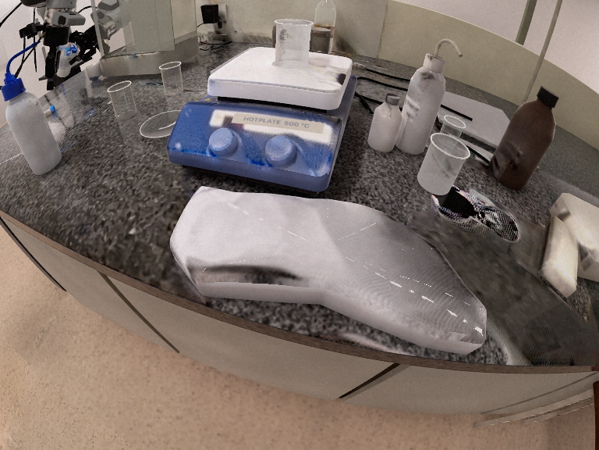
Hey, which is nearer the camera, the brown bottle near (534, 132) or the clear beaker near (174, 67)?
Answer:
the brown bottle
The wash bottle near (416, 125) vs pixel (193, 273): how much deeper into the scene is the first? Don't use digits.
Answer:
one hundred fifty-three millimetres
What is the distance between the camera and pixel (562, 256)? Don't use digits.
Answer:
two hundred seventy-four millimetres
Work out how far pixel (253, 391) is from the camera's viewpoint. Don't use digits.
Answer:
nine hundred eighty-four millimetres
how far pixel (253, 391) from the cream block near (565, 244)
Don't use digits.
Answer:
one thousand one hundred seven millimetres
